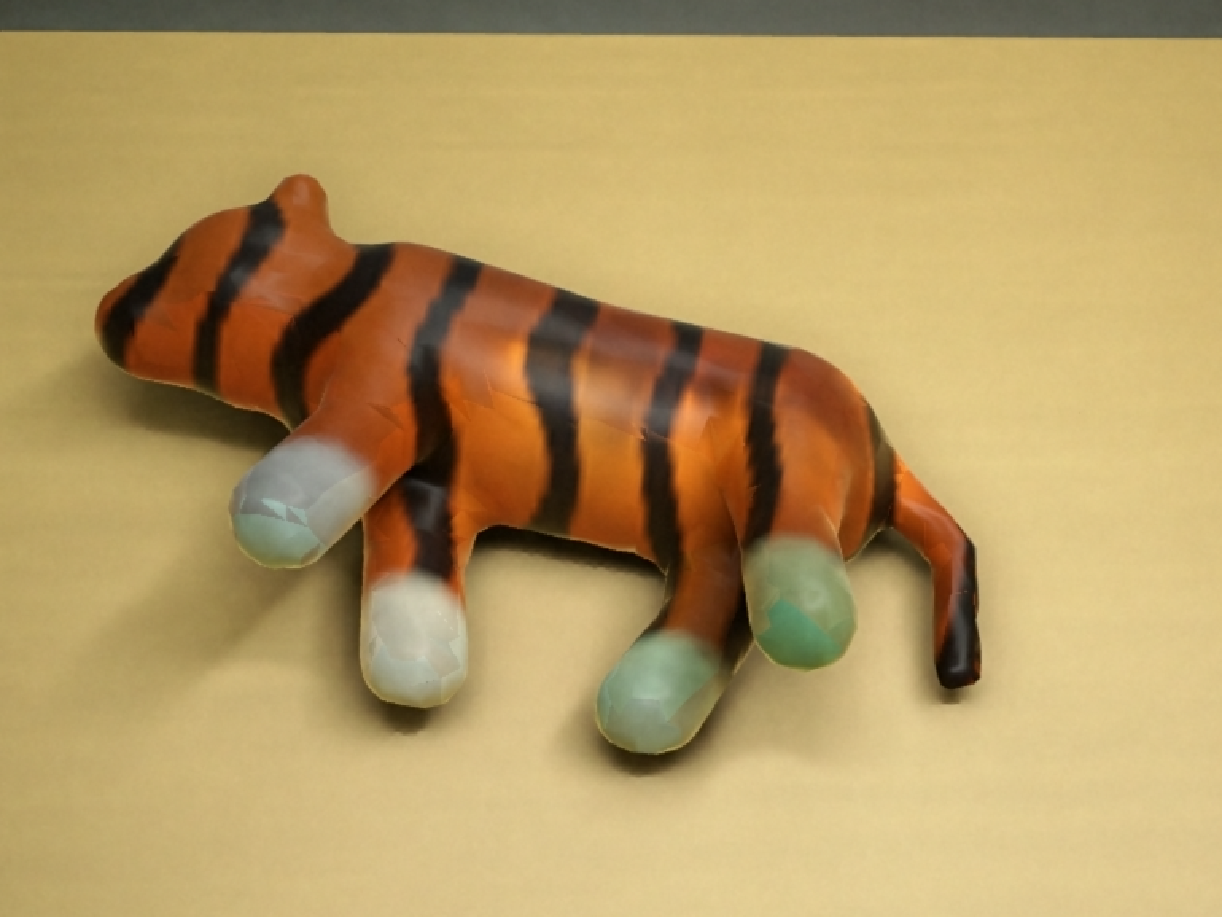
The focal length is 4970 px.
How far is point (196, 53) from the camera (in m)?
0.518
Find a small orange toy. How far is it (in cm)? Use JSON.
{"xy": [670, 454], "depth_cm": 45.7}
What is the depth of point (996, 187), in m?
0.515
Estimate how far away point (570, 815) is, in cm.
44.3
